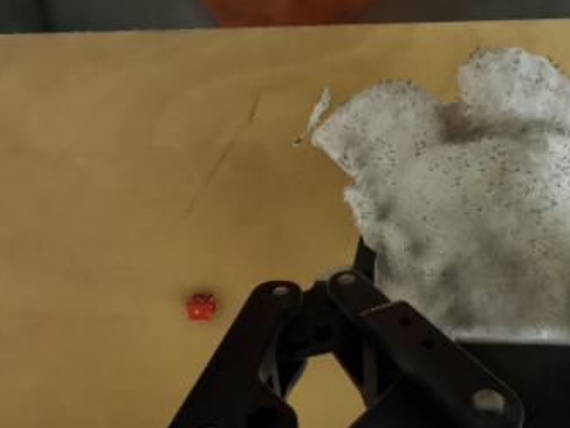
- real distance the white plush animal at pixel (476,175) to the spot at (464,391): 65 millimetres.
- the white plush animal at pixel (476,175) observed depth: 109 millimetres.
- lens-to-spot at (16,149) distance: 314 millimetres.
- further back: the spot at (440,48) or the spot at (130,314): The spot at (130,314).
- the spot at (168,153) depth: 288 millimetres.
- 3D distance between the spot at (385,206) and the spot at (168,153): 195 millimetres.
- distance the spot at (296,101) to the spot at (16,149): 187 millimetres.
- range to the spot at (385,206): 125 millimetres.
